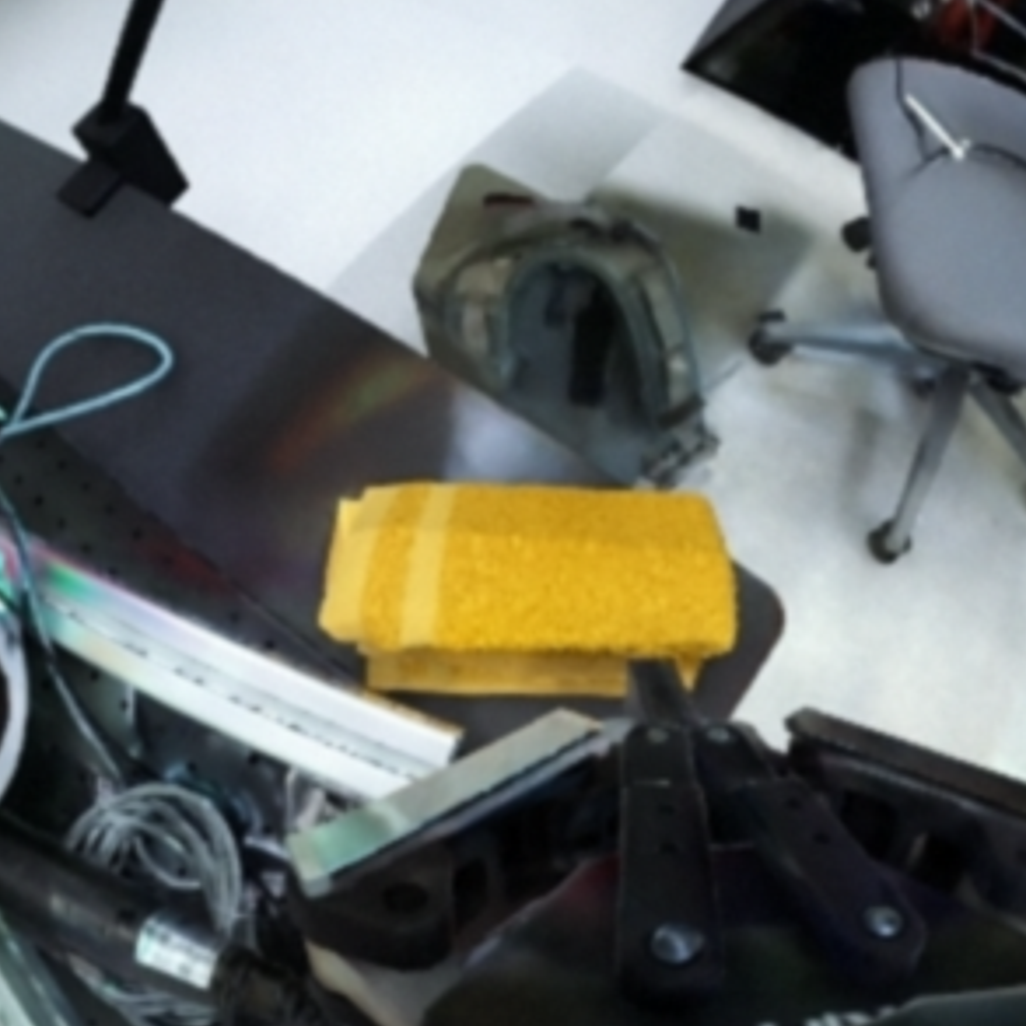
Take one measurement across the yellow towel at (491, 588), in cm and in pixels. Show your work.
Real span ≈ 17.0 cm
Endpoints: (326, 585), (734, 593)
Span in the image = √((734 - 326)² + (593 - 585)²) = 408 px
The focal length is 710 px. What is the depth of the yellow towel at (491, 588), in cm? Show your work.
Depth = focal length × real span / span in the image = 710 × 17.0 / 408 = 29.6 cm
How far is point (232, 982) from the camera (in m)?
0.249
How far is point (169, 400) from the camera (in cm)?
36.3
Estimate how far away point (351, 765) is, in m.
0.279
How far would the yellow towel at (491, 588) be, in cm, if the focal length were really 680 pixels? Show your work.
Depth = focal length × real span / span in the image = 680 × 17.0 / 408 = 28.3 cm
